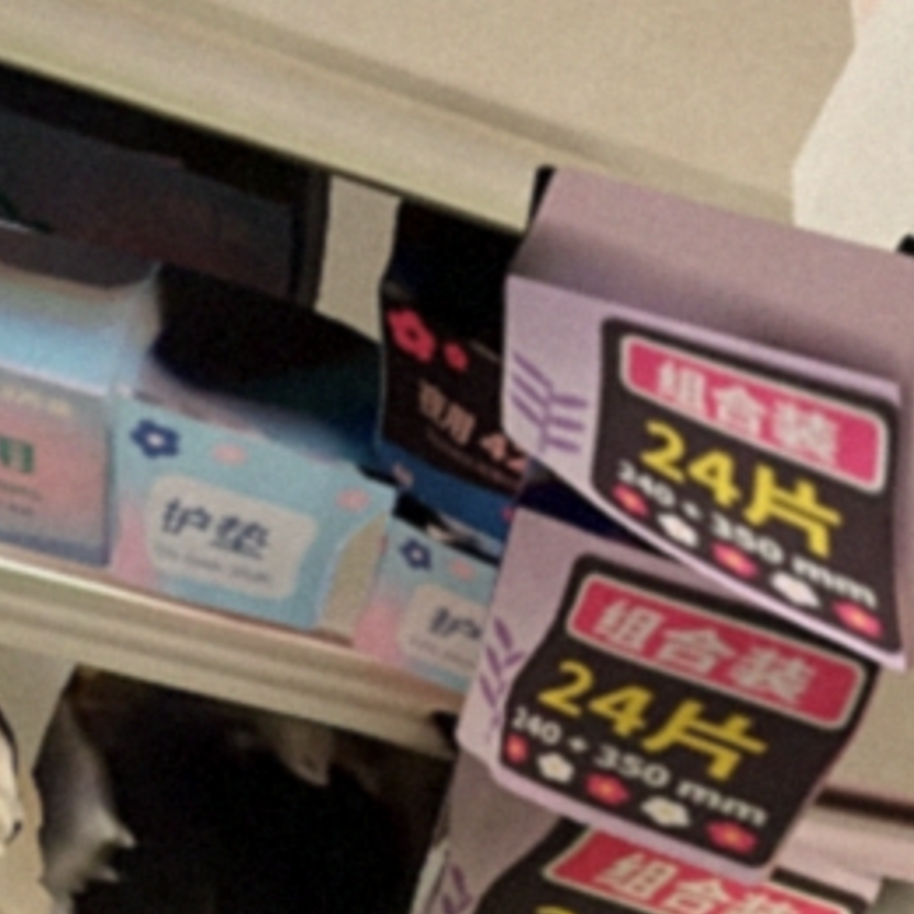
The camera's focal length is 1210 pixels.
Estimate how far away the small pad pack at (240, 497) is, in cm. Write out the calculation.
Real size ~ 13.5 cm
Edge pixels: (214, 605), (290, 301)
Size in the image = sqrt((290 - 214)**2 + (605 - 301)**2) = 313 px
Depth = focal length * real size / size in the image = 1210 * 13.5 / 313 = 52.2 cm
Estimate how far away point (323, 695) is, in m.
0.569
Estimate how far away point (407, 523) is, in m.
0.491
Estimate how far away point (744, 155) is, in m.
0.396
